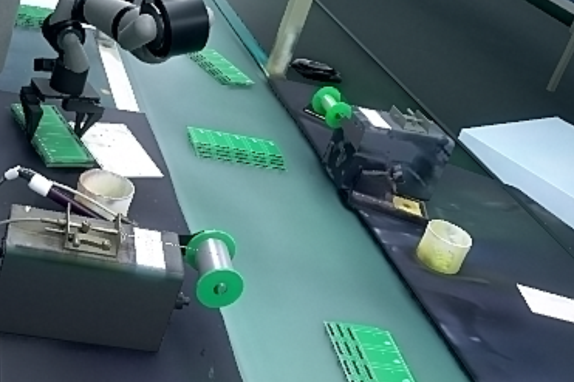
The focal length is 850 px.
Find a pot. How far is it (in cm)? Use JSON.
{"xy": [449, 257], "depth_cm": 148.9}
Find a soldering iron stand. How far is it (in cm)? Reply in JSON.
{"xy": [381, 184], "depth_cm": 163.8}
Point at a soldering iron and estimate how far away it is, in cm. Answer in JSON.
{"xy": [61, 197], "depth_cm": 110.3}
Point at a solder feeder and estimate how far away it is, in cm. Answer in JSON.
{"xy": [424, 161], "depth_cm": 170.3}
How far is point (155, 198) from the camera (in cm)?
140.0
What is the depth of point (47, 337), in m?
1.00
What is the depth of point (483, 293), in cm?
148.1
